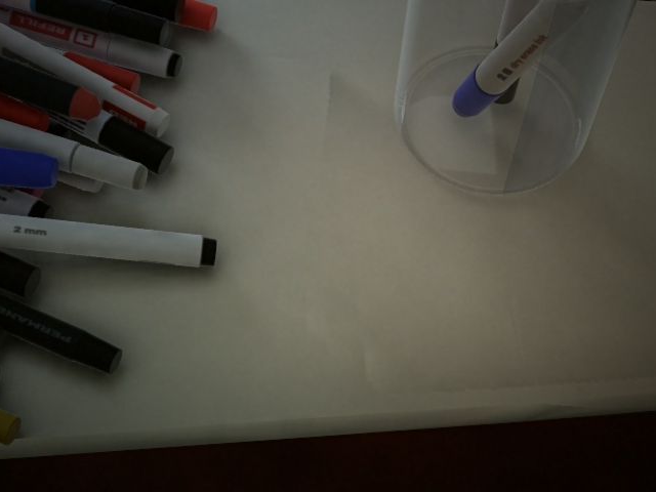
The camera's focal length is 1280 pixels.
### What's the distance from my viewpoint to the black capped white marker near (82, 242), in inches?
I'd estimate 23.1 inches.

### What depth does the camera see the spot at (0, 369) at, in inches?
It's 22.6 inches away.

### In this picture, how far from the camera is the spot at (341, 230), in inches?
Somewhere near 24.4 inches.

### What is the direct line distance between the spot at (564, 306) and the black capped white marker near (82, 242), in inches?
I get 8.9 inches.

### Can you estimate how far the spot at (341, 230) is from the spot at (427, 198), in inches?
About 1.8 inches, straight-line.

